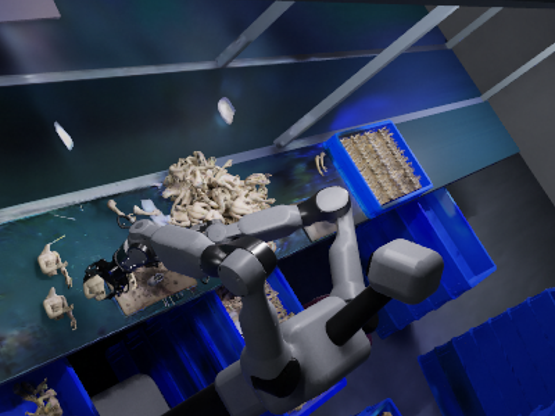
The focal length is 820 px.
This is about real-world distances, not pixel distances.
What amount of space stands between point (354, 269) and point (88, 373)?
1.203 meters

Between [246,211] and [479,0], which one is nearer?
[479,0]

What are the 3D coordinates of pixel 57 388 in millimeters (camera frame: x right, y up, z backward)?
(-594, -490, -2244)

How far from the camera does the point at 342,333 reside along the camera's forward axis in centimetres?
205.5

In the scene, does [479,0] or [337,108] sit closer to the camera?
[479,0]

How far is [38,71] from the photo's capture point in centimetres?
258.7

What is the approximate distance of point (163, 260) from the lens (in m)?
1.913

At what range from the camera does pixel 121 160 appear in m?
2.649

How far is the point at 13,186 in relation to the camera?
229.7 centimetres

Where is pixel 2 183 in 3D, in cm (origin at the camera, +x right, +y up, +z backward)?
(-75.6, 6.7, -227.6)

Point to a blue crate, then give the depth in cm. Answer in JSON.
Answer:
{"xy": [348, 176], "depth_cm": 349.9}

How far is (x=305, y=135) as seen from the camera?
3513 millimetres

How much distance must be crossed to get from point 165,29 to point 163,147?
1.991 feet

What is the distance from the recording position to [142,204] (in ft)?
8.504

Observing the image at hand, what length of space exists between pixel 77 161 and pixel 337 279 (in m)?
0.875

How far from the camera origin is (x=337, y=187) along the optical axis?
7.833 ft

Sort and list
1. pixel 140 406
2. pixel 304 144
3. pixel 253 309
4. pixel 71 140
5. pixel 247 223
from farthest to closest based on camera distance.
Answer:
pixel 304 144, pixel 140 406, pixel 71 140, pixel 247 223, pixel 253 309

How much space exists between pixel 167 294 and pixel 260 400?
489 millimetres
